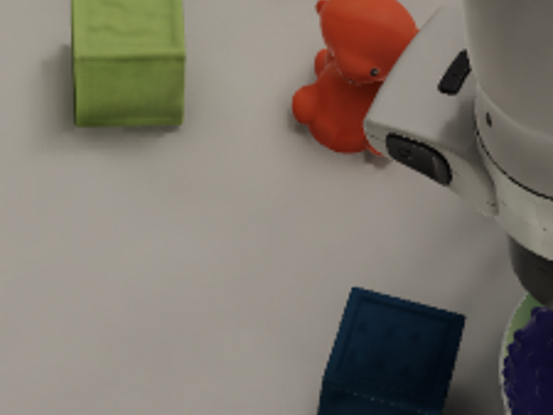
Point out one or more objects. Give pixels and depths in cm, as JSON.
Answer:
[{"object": "light green block", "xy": [126, 67], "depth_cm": 128.2}, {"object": "dark blue block", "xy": [377, 345], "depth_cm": 119.1}]

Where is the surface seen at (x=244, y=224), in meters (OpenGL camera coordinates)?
(-0.016, -0.008, -1.290)

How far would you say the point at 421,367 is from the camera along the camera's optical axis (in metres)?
1.186

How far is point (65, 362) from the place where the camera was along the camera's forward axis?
1239mm

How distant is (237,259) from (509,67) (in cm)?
40.0

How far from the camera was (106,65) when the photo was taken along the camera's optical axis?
1279 mm

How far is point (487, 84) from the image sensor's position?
3.022 feet

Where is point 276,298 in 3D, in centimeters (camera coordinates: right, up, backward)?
(0.0, -4.4, -126.6)

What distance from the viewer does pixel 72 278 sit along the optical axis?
1266mm

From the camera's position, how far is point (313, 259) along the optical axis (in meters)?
1.280

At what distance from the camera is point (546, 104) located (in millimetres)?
903

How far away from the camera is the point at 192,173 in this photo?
1306 millimetres

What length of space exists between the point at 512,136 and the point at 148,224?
0.374m
